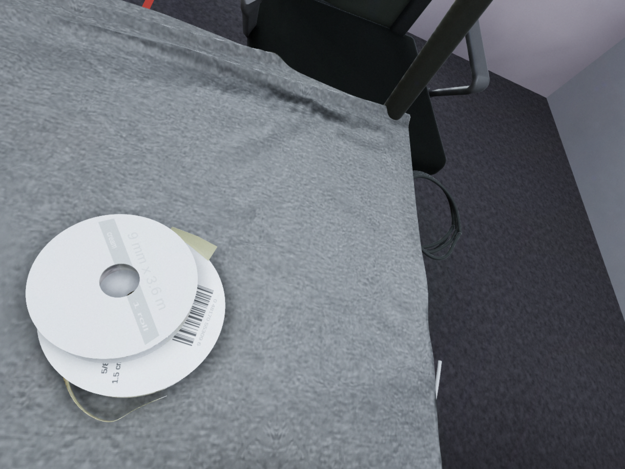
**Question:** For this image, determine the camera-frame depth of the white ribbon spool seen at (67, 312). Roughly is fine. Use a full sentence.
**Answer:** In camera coordinates, the white ribbon spool seen at (67, 312) has a depth of 7 inches.

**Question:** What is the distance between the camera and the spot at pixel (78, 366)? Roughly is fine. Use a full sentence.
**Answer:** By my estimate, the spot at pixel (78, 366) is 7 inches from the camera.

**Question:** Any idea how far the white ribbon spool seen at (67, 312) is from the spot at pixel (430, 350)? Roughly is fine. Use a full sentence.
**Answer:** The vector from the white ribbon spool seen at (67, 312) to the spot at pixel (430, 350) has a length of 10 inches.

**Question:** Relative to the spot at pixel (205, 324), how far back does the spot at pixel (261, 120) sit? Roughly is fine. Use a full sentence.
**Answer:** Along the viewing axis, the spot at pixel (261, 120) lies beyond the spot at pixel (205, 324) by 4 inches.

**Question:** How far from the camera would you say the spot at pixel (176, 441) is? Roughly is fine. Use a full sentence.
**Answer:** The range from the camera to the spot at pixel (176, 441) is 8 inches.

